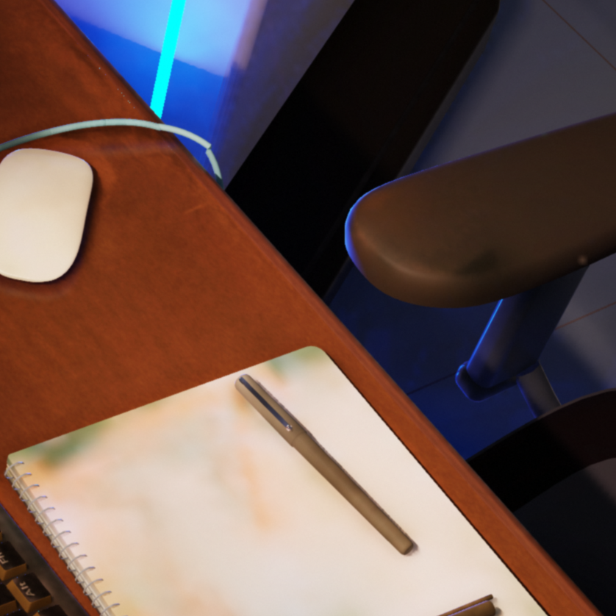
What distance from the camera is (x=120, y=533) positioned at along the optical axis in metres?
1.31

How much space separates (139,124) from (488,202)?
0.839ft

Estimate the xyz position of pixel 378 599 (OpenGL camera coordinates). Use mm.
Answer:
(38, -157, -1310)

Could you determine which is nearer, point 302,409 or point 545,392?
point 302,409

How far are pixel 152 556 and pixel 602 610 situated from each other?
1.692ft

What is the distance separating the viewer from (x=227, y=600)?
4.232ft

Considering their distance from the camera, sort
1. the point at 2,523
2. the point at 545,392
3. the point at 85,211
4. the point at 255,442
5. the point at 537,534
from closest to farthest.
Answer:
the point at 2,523 → the point at 255,442 → the point at 85,211 → the point at 537,534 → the point at 545,392

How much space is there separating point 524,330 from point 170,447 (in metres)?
0.52

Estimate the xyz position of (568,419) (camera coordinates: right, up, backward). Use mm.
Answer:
(197, -84, -1832)

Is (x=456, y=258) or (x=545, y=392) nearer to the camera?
(x=456, y=258)

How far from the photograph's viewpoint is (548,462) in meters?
1.80

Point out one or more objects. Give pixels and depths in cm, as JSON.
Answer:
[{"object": "white computer mouse", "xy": [45, 248], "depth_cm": 144.0}]

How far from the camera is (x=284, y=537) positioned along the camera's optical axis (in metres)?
1.33

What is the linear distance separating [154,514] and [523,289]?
405 millimetres

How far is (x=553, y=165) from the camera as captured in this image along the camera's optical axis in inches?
66.08

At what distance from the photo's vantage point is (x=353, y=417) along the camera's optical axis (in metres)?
1.40

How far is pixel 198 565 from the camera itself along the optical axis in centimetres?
130.3

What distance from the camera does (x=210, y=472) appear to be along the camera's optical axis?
1.35 meters
